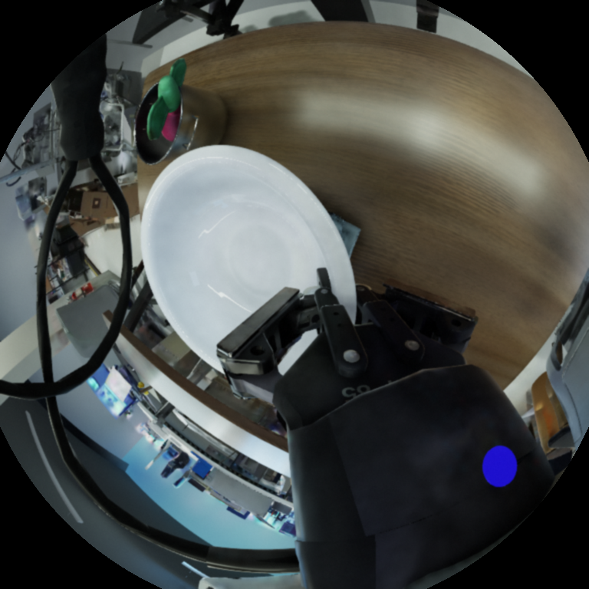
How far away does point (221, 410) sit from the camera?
214mm

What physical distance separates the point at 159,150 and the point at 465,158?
0.313 metres

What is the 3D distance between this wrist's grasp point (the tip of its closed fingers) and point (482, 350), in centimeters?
19.6

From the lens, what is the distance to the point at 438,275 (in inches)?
6.83

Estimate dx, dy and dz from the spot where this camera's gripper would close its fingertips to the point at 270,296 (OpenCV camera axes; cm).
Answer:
(-5.2, 1.4, 5.6)

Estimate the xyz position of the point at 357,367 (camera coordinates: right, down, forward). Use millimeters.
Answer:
(21, 25, 72)

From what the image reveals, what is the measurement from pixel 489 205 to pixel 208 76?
32.0 centimetres

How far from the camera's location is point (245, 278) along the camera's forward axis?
23.2 centimetres

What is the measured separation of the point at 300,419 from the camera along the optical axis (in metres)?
0.062

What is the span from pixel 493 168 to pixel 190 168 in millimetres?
232

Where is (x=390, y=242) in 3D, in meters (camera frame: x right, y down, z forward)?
(0.085, -0.046, 0.181)

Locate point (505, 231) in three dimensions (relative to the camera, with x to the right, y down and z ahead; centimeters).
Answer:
(18.3, -5.4, 12.5)

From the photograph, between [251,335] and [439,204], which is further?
[439,204]

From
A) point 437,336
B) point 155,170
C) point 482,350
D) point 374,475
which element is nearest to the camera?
point 374,475

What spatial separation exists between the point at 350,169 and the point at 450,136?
9.4 cm

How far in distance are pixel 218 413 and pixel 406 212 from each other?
0.272 meters

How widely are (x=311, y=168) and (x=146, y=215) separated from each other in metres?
0.153

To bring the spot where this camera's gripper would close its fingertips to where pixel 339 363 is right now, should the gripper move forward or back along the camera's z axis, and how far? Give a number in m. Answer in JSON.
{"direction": "back", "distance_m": 0.099}

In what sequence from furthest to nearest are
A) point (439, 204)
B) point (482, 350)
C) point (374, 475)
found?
point (482, 350) > point (439, 204) > point (374, 475)

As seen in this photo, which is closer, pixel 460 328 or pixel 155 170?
pixel 460 328

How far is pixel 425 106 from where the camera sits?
0.360ft

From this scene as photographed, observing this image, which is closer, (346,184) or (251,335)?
(251,335)

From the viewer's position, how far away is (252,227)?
199 mm

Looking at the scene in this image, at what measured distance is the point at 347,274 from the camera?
11.2cm

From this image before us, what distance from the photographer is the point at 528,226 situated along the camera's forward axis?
0.361 feet

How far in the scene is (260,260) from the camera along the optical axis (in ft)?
0.699

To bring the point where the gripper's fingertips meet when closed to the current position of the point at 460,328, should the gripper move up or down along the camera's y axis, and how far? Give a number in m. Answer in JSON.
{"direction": "down", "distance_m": 0.029}
